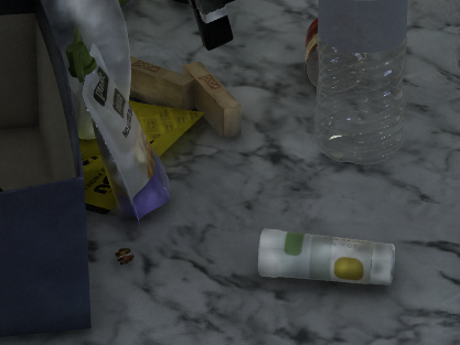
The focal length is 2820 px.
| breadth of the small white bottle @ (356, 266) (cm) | 3 |
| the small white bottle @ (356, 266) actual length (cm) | 8 |
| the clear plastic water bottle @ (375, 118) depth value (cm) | 201 |
